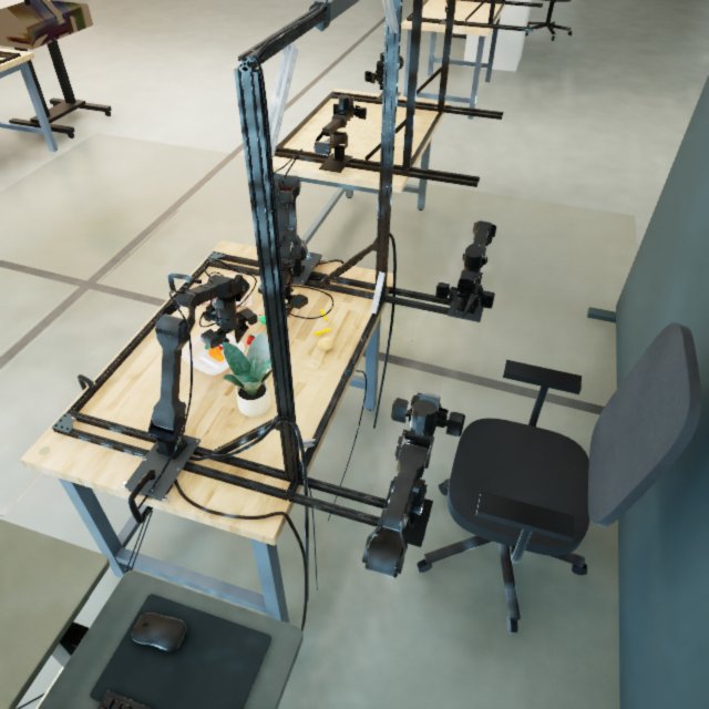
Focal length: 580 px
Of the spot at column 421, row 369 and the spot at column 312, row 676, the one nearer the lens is the spot at column 312, row 676.
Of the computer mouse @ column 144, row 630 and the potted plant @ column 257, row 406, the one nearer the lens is the computer mouse.
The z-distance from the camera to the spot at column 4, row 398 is 2.85 metres.
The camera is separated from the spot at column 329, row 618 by 2.08 metres.
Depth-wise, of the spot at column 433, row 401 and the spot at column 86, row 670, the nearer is the spot at column 86, row 670.
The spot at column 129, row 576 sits 1.32 metres from the camera.
